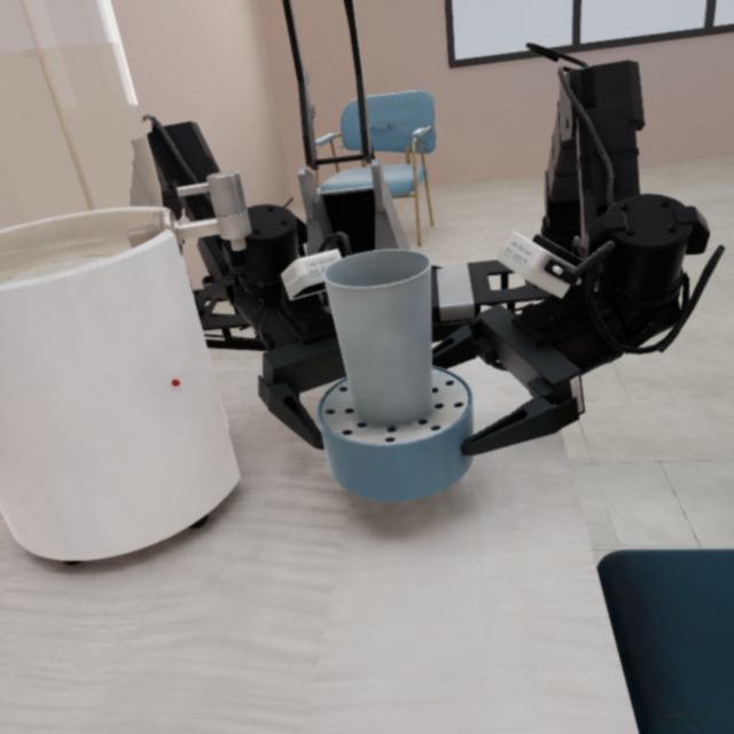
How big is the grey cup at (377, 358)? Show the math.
Physical size ≈ 12.7 cm
Edges: (377, 250), (377, 424)
Size in pixels = 424 - 250 = 174 px
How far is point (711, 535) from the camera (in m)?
1.42
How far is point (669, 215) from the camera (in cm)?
44.2
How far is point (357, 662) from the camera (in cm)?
39.6
